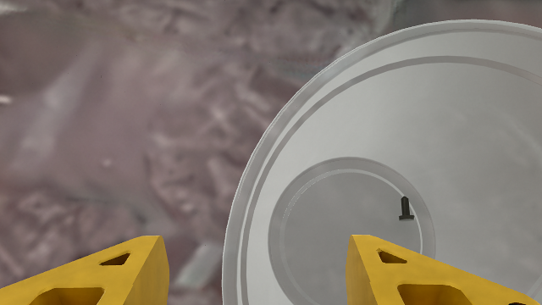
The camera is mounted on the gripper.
> How far forward along the gripper's pointing direction does the screw sit relative to the gripper's fingertips?
A: 93 mm
B: 47 mm
A: 93 mm
> How far forward along the gripper's pointing direction does the point at (26, 55) sit relative to the gripper's fingertips?
A: 298 mm
B: 142 mm
B: 142 mm
> How far forward along the gripper's pointing direction does the point at (10, 152) sit relative to the gripper's fingertips?
A: 107 mm
B: 341 mm
C: 608 mm
D: 192 mm
A: 107 mm
> How far forward along the gripper's pointing direction does the point at (202, 82) sit relative to the gripper's fingertips?
A: 70 mm
B: 137 mm
B: 137 mm
> How far sideways must you move the gripper to be aligned with the screw?
A: left: 70 mm
B: right: 70 mm
B: right: 70 mm
> Is the point at (202, 82) on the gripper's line, within 22 mm?
A: Yes
B: No
B: No
> How far should the hand move laterally to line up with the point at (10, 152)?
A: right: 125 mm
B: left: 125 mm
B: left: 125 mm
> Horizontal alignment with the point at (26, 55) requires moving which way, left or right?
A: left
B: right
A: left
